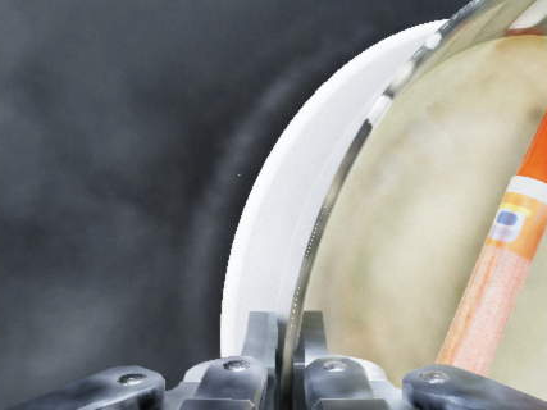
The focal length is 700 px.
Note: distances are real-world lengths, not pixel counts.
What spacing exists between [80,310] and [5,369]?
2.4cm

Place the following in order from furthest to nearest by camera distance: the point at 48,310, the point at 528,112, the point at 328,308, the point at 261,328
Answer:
the point at 528,112
the point at 328,308
the point at 48,310
the point at 261,328

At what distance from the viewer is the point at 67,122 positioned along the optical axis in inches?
7.22

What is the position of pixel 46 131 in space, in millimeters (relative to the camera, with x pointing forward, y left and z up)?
(181, 58, 19)

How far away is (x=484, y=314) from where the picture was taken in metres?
0.218

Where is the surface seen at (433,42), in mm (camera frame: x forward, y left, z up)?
(155, -36, 36)

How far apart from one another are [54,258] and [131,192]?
27mm

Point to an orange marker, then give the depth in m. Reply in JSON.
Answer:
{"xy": [527, 228], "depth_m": 0.219}

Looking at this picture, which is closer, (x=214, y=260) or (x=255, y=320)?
(x=255, y=320)

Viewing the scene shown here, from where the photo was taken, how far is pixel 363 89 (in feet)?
0.694

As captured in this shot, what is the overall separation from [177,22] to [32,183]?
0.059 m

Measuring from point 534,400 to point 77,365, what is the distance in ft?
0.408

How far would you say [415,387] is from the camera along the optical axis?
0.124m

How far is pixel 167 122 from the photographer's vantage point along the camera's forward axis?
196mm

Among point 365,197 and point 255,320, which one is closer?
point 255,320

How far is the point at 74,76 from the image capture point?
18.3cm

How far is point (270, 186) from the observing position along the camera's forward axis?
0.199 meters

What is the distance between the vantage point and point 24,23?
0.175 metres
